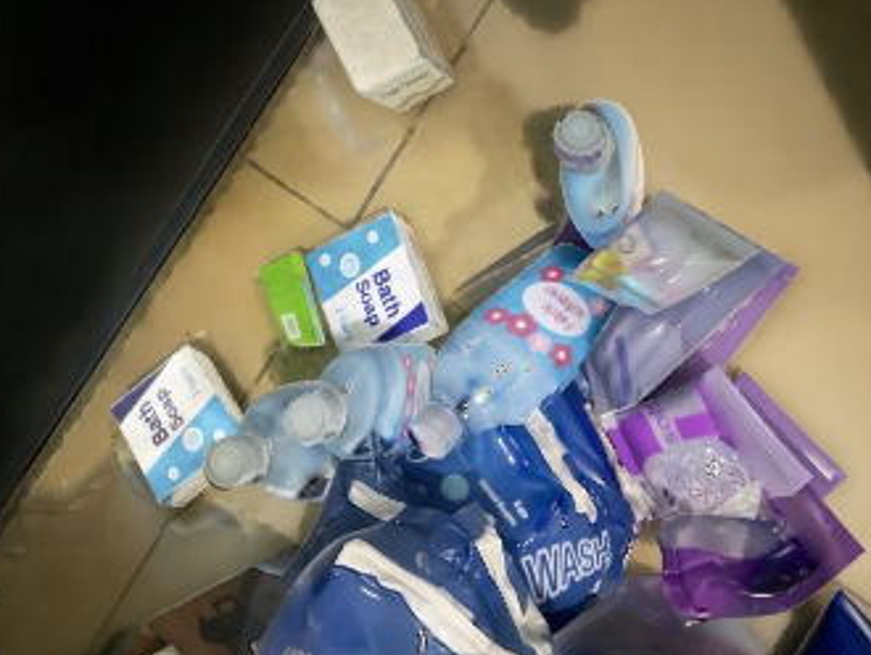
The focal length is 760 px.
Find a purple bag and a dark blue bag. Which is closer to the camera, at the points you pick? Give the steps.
Purple bag: pixel (729, 558), depth ≈ 45.4 cm
Dark blue bag: pixel (357, 603), depth ≈ 38.4 cm
Comparison: 38.4 < 45.4
Closer: dark blue bag
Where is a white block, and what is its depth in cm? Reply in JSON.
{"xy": [384, 69], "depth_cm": 53.9}
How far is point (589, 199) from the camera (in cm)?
43.7
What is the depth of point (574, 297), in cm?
54.0
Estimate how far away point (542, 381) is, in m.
0.499
